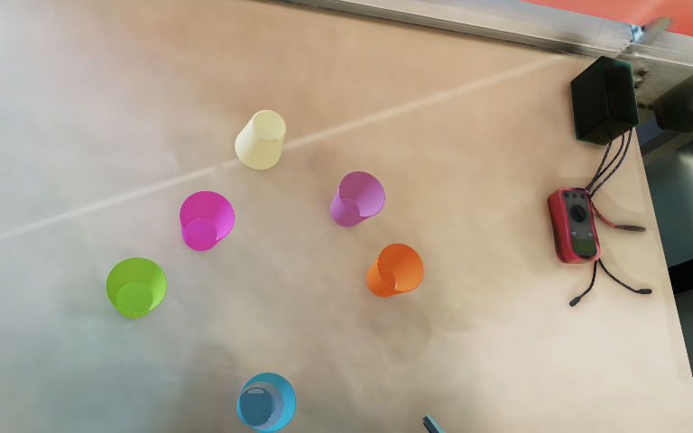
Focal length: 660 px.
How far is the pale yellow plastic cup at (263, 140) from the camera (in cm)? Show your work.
True span: about 6.8 cm
Opposite edges: (242, 129), (281, 149)
Span in pixels = sqrt((281 - 242)^2 + (149 - 129)^2) = 44 px
Distance = focal length * true span / span in pixels = 660 * 6.8 / 44 = 102.0 cm
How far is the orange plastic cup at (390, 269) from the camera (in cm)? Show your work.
True span: about 9.3 cm
Opposite edges: (366, 275), (422, 262)
Span in pixels = sqrt((422 - 366)^2 + (275 - 262)^2) = 57 px
Distance = focal length * true span / span in pixels = 660 * 9.3 / 57 = 107.7 cm
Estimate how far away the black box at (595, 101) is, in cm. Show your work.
True span: about 12.3 cm
Opposite edges: (572, 104), (635, 97)
Span in pixels = sqrt((635 - 572)^2 + (104 - 97)^2) = 63 px
Distance = focal length * true span / span in pixels = 660 * 12.3 / 63 = 128.9 cm
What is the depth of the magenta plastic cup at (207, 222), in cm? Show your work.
True span: about 8.9 cm
Opposite edges: (207, 191), (207, 249)
Span in pixels = 249 - 191 = 58 px
Distance = focal length * true span / span in pixels = 660 * 8.9 / 58 = 101.3 cm
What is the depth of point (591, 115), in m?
1.294
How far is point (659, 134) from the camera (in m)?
1.873
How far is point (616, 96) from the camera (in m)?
1.267
